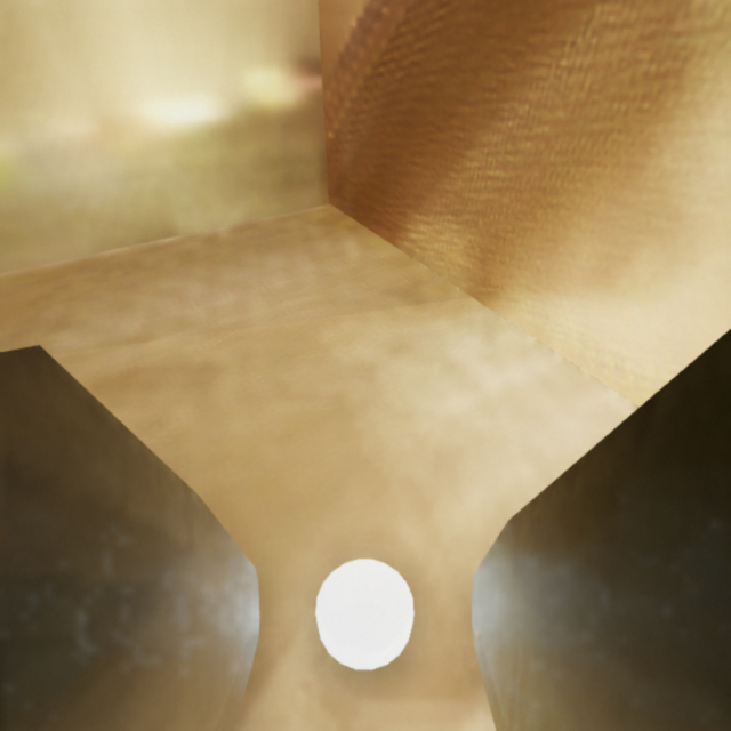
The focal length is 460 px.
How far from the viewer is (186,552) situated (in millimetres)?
41

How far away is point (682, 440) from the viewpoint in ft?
0.072

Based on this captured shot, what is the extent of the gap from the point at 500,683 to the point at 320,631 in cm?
3.6

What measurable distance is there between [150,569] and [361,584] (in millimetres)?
56

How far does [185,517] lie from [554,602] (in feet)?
0.104

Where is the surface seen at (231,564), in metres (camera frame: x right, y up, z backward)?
(-0.016, -0.023, -0.054)

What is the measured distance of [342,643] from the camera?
0.249ft

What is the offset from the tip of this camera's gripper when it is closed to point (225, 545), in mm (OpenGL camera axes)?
(-15, 6, 14)

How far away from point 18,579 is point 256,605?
5.0 centimetres

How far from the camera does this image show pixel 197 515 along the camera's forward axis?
0.142 feet

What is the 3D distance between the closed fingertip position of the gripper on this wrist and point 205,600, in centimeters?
2.5

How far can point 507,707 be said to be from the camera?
0.050m

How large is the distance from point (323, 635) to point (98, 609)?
0.193 ft

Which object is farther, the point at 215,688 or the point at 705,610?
the point at 215,688

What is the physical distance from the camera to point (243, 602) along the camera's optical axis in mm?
60

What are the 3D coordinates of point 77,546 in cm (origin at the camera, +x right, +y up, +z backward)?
(-1.7, -1.0, -2.6)

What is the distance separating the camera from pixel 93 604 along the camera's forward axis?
2.8 cm

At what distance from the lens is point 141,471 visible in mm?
33

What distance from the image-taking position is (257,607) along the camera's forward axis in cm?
6.7

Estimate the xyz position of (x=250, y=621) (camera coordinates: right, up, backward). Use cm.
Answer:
(-1.6, -3.5, -6.3)

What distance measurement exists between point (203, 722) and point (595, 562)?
41 millimetres

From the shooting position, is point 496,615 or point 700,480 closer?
point 700,480

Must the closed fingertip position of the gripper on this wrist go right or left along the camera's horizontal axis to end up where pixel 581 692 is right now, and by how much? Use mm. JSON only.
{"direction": "right", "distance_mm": 16}

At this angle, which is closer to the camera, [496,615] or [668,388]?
[668,388]
